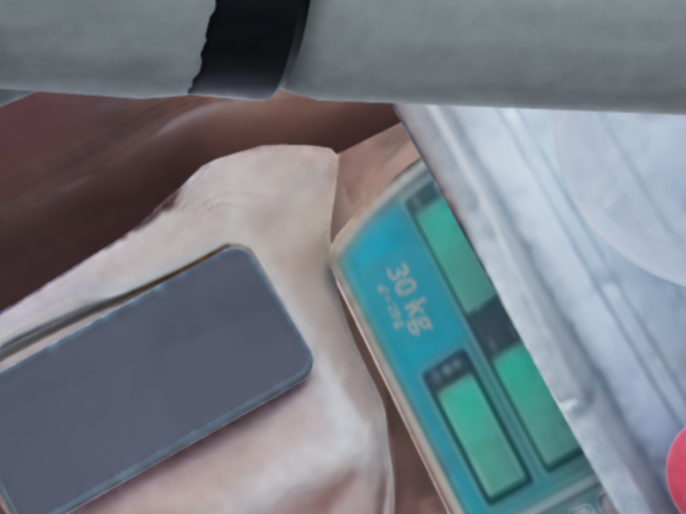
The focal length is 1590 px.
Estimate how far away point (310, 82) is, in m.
0.372
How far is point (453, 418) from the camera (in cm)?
74.7
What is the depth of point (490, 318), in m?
0.737
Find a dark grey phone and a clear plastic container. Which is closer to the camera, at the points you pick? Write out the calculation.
Dark grey phone: pixel (24, 430), depth ≈ 73.5 cm
Clear plastic container: pixel (604, 182), depth ≈ 63.8 cm
Compare the depths: 63.8 < 73.5
Closer to the camera: clear plastic container
